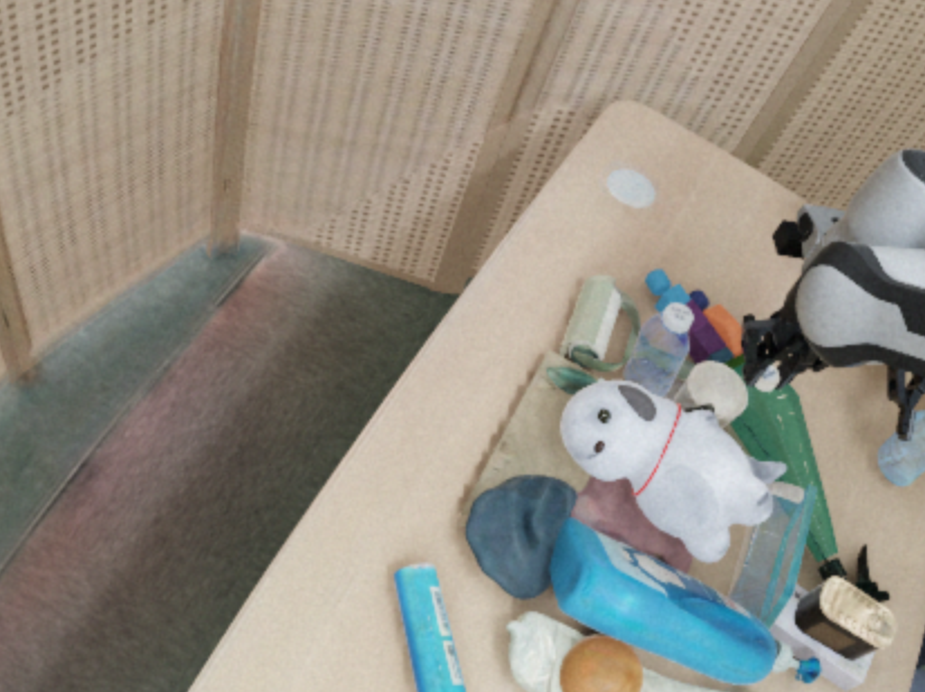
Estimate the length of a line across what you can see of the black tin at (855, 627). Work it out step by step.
Physical size ≈ 10.5 cm
Opposite edges: (804, 593), (885, 647)
Size in pixels = √((885 − 804)² + (647 − 593)²) = 97 px
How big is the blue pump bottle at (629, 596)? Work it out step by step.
Physical size ≈ 24.6 cm
Opposite edges: (551, 557), (772, 667)
Size in pixels = √((772 − 551)² + (667 − 557)²) = 247 px
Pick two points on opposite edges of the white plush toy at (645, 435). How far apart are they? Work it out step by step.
Physical size ≈ 22.1 cm
Opposite edges: (584, 387), (756, 523)
Size in pixels = √((756 − 584)² + (523 − 387)²) = 219 px
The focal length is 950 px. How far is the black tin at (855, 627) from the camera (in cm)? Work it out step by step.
Distance = focal length × physical size ÷ size in pixels = 950 × 10.5 ÷ 97 = 102.8 cm
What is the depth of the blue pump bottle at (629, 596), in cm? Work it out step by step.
Distance = focal length × physical size ÷ size in pixels = 950 × 24.6 ÷ 247 = 94.6 cm
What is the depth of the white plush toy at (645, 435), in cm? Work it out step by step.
Distance = focal length × physical size ÷ size in pixels = 950 × 22.1 ÷ 219 = 95.9 cm
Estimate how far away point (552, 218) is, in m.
1.211
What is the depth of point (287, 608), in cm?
88.1
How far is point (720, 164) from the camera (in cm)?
136.8
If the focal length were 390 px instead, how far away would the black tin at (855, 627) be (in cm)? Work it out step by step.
Distance = focal length × physical size ÷ size in pixels = 390 × 10.5 ÷ 97 = 42.2 cm
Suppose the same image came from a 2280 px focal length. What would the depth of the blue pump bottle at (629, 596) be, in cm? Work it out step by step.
Distance = focal length × physical size ÷ size in pixels = 2280 × 24.6 ÷ 247 = 227.1 cm
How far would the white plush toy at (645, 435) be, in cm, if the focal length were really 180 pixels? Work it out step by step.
Distance = focal length × physical size ÷ size in pixels = 180 × 22.1 ÷ 219 = 18.2 cm
